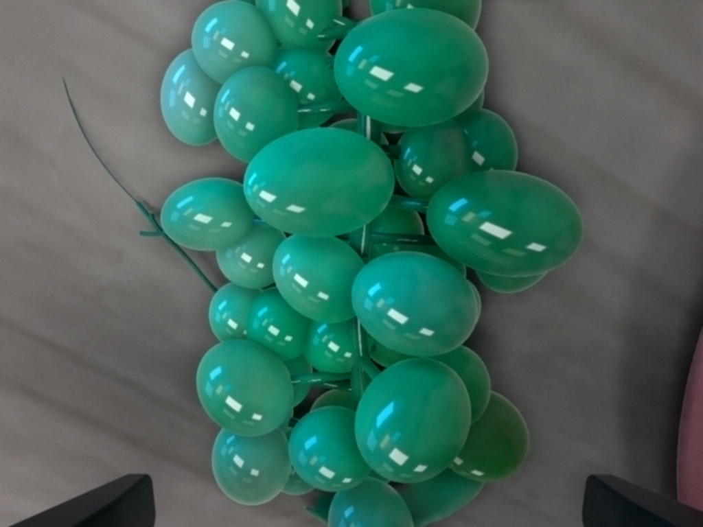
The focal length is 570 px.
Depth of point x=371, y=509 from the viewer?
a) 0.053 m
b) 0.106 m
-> b)
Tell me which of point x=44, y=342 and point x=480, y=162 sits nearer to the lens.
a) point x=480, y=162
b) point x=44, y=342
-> a)
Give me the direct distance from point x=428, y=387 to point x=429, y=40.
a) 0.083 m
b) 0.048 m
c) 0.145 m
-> b)
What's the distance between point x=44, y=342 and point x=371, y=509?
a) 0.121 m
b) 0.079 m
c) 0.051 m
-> b)
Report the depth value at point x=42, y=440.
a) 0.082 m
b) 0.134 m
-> b)
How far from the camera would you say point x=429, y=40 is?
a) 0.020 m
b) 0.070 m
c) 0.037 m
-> b)
